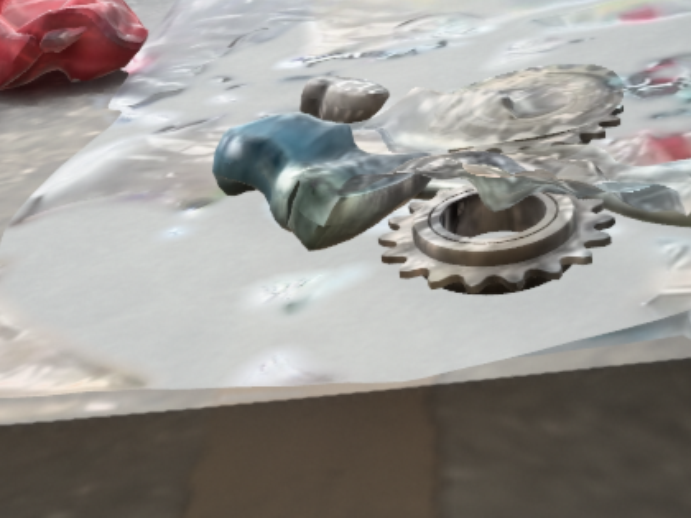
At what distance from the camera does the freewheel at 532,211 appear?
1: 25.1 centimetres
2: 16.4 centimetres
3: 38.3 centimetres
3: 38.3 centimetres
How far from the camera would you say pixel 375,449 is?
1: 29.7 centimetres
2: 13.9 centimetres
1: 29.7 centimetres
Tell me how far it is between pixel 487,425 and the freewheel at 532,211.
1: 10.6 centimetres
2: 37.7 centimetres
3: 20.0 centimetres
1: 10.6 centimetres
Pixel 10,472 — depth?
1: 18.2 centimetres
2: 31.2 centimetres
2: 31.2 centimetres
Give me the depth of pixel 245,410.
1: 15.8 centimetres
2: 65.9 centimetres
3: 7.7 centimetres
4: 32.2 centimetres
4: 32.2 centimetres
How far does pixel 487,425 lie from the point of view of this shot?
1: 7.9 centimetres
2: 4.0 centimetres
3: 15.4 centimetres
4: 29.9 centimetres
4: 29.9 centimetres
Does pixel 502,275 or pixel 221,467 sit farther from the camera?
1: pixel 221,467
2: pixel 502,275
2: pixel 502,275
